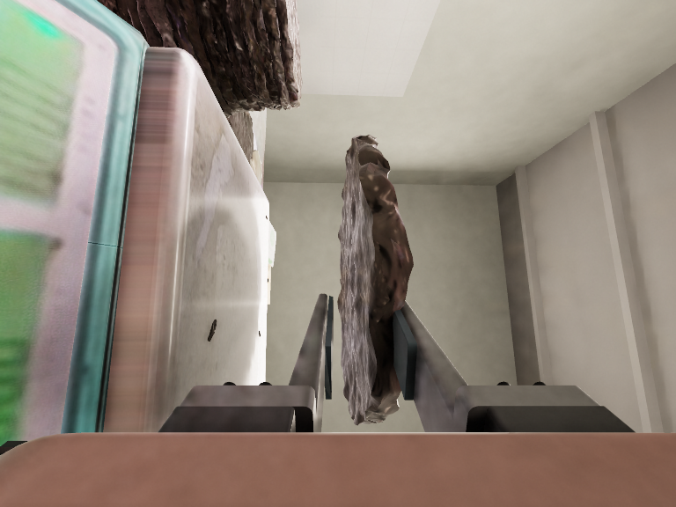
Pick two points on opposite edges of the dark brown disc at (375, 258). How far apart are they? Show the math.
Actual size ~ 13.9 cm
Edge pixels: (373, 423), (377, 142)
Size in pixels = sqrt((377 - 373)**2 + (423 - 142)**2) = 281 px
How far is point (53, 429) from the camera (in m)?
0.101
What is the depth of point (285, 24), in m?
0.291
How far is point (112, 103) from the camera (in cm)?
12.6
